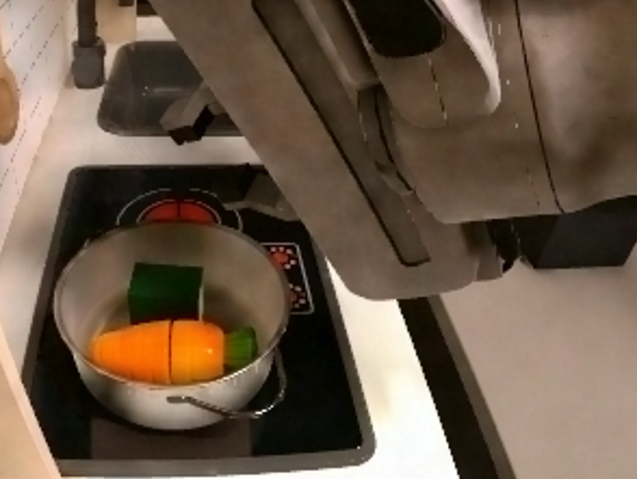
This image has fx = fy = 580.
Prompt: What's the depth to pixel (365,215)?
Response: 24.9 centimeters

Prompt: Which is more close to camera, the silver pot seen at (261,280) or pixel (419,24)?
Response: pixel (419,24)

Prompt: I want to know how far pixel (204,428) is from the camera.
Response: 28.1 centimeters

